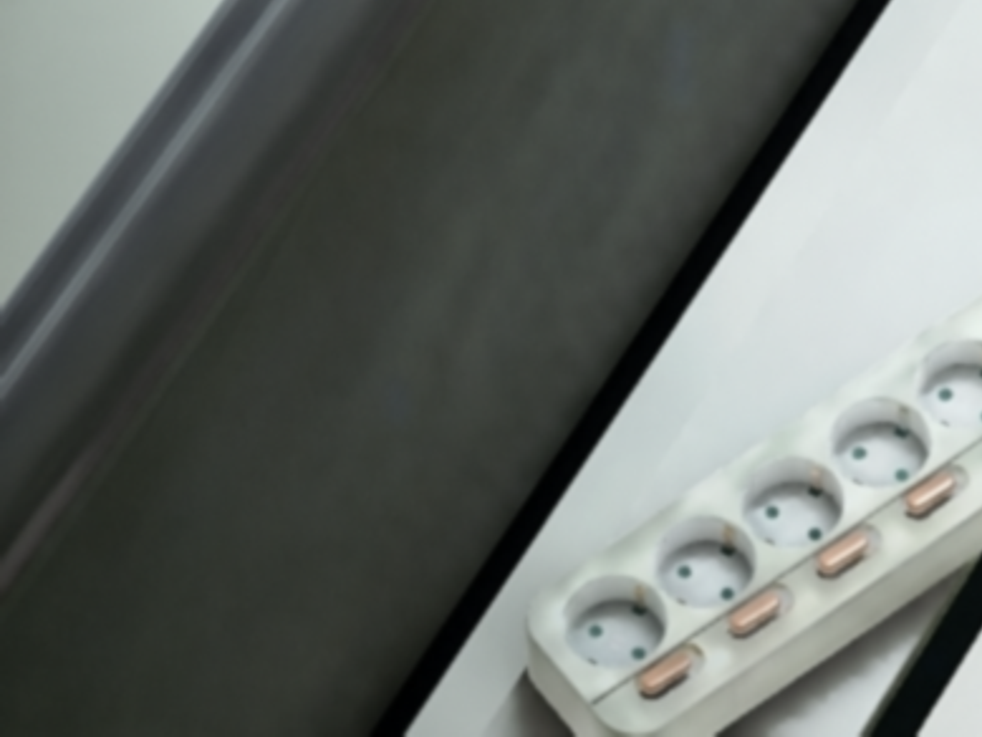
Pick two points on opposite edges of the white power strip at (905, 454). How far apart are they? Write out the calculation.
Physical size ≈ 8.3 cm
Edge pixels: (853, 378), (974, 557)
Size in the image = √((974 − 853)² + (557 − 378)²) = 216 px
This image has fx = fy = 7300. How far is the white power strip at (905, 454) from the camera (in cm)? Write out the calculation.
Depth = focal length × physical size ÷ size in the image = 7300 × 8.3 ÷ 216 = 280.5 cm
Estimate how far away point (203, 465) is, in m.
2.472
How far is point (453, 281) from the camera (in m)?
2.639
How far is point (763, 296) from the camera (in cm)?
287.2
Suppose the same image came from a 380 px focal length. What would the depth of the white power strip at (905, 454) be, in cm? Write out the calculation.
Depth = focal length × physical size ÷ size in the image = 380 × 8.3 ÷ 216 = 14.6 cm
